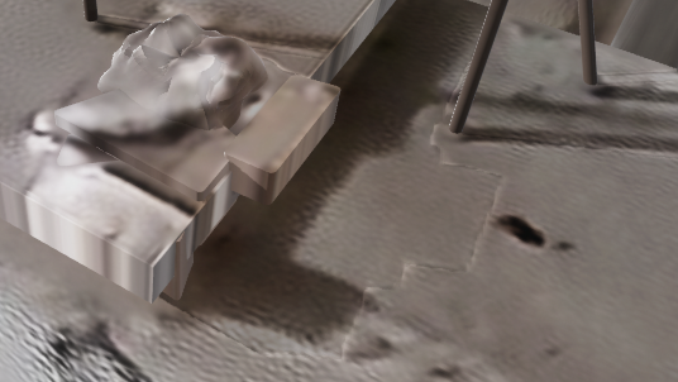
camera-to-spot at pixel 181,280 distance (m) ... 0.14
camera-to-spot at pixel 237,57 distance (m) ... 0.15
depth of the spot at pixel 178,262 (m) ... 0.13
the spot at pixel 197,180 distance from lens (m) ... 0.13
